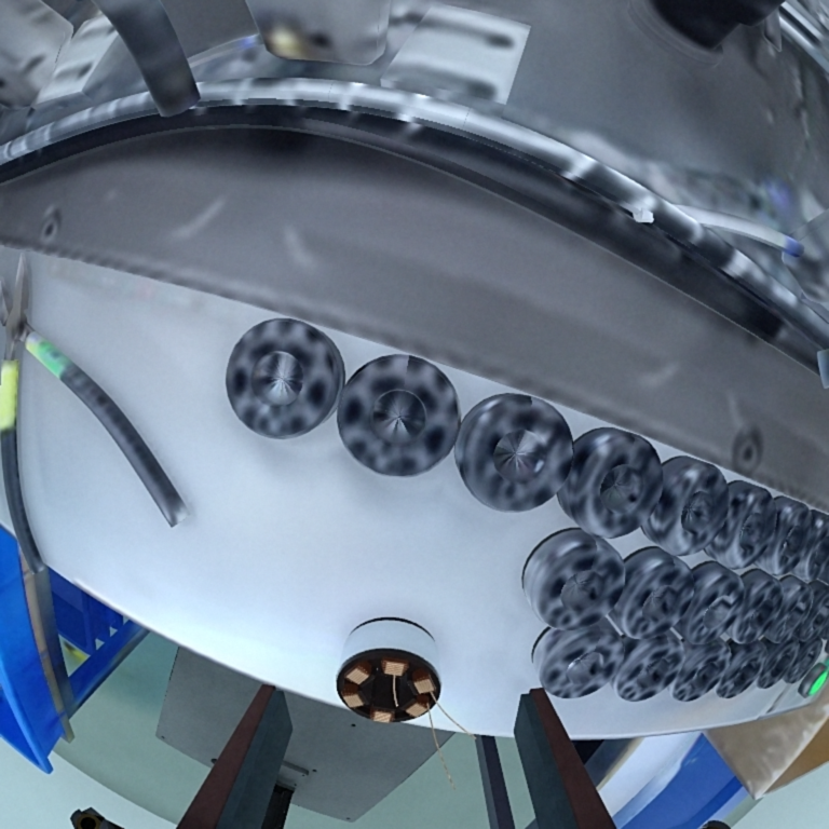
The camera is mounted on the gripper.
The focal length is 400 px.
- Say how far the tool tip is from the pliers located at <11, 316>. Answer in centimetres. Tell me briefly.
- It's 22.6cm.
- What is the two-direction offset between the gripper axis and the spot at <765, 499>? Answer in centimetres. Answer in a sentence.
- It's 14.2cm to the right and 5.8cm up in the gripper's frame.
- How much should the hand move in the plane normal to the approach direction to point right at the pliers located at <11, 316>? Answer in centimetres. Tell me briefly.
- Go 18.0cm to the left and 13.5cm up.
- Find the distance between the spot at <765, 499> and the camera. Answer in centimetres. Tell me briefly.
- I'd estimate 11.5cm.
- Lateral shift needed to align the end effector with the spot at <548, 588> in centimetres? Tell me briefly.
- Probably 4.7cm to the right.
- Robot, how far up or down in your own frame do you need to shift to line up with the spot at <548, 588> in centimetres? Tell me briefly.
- Moving 3.5cm up aligns it.
